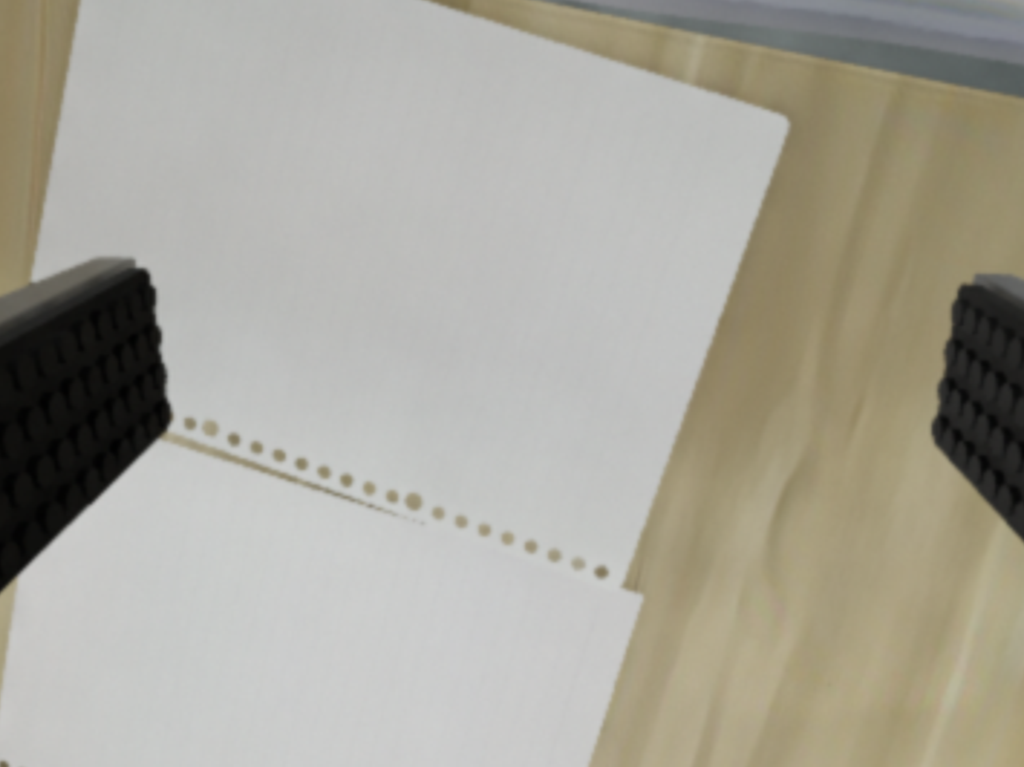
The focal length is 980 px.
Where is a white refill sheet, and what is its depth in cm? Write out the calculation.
Pixel: (229, 145)
Edges: (54, 139), (706, 356)
Span in pixels = √((706 − 54)² + (356 − 139)²) = 687 px
Physical span ≈ 25.5 cm
Depth = focal length × physical span / span in pixels = 980 × 25.5 / 687 = 36.4 cm
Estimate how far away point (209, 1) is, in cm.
34.6
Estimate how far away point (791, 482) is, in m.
0.354
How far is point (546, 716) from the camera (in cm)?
38.7
